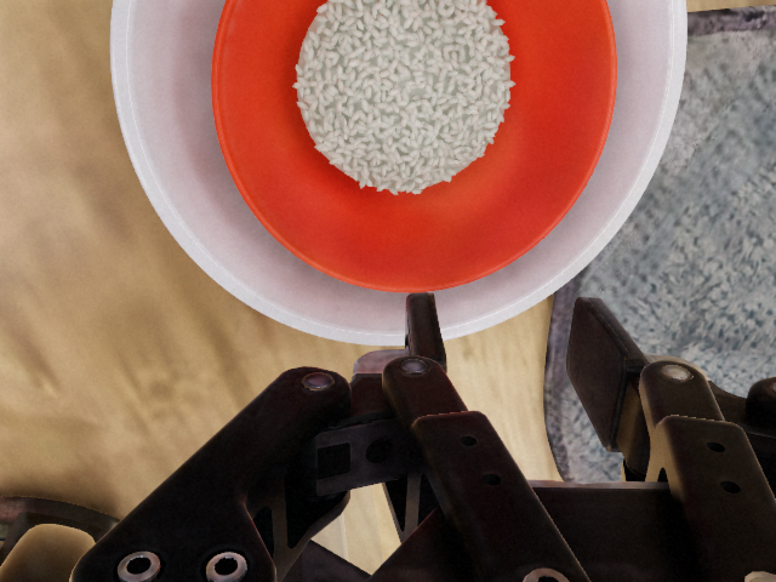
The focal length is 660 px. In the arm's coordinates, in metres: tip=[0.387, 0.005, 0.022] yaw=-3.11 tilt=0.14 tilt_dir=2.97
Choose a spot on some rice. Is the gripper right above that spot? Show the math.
Rice: pixel (404, 95)
Where the gripper would land: (449, 245)
Offset right in the image ≈ -0.018 m
Offset up in the image ≈ 0.051 m
Image right, in the arm's axes = (cos(yaw), sin(yaw)) = (cos(-3.11), sin(-3.11)) = (-1.000, -0.032)
Image up, in the arm's axes = (-sin(yaw), cos(yaw)) = (0.032, -1.000)
Move = offset right · image right + offset up · image up = -0.018 · (-1.000, -0.032) + 0.051 · (0.032, -1.000) = (0.020, -0.050) m
Goal = tip + move = (0.387, 0.005) + (0.020, -0.050) = (0.407, -0.045) m
Distance to move = √(0.020² + (-0.050)²) = 0.054 m
Lined up (within 0.02 m)? 0.054 ≥ 0.02, so no
